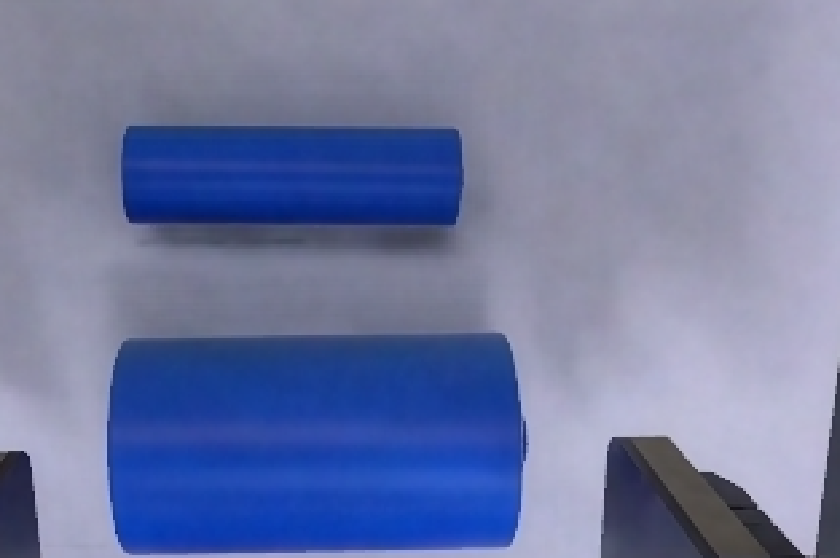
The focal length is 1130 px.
> How wide is the large blue cylinder at column 350, row 481 from the gripper's point of view?
32 mm.
> How wide is the thin blue rod, so I know how far to open the claw?
14 mm.
> Give the 3D distance separating the thin blue rod at column 428, row 167 and the large blue cylinder at column 350, row 481.
46 mm.
> Guess the length of the large blue cylinder at column 350, row 481.
58 mm.
> How long is the thin blue rod at its longest point?
49 mm.
